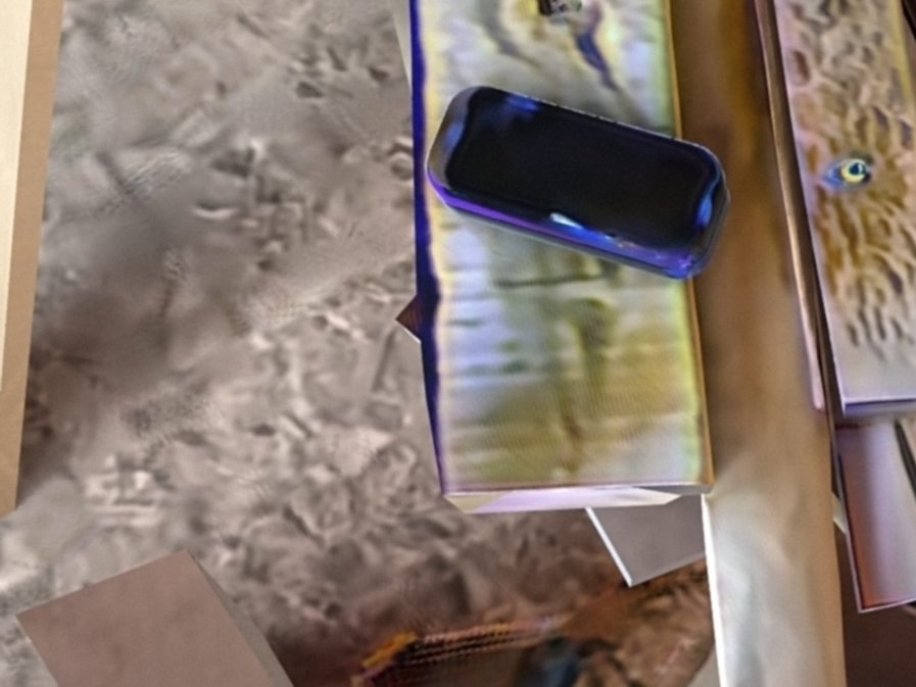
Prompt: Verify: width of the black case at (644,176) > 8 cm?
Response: nope

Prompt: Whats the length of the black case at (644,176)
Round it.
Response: 13 cm

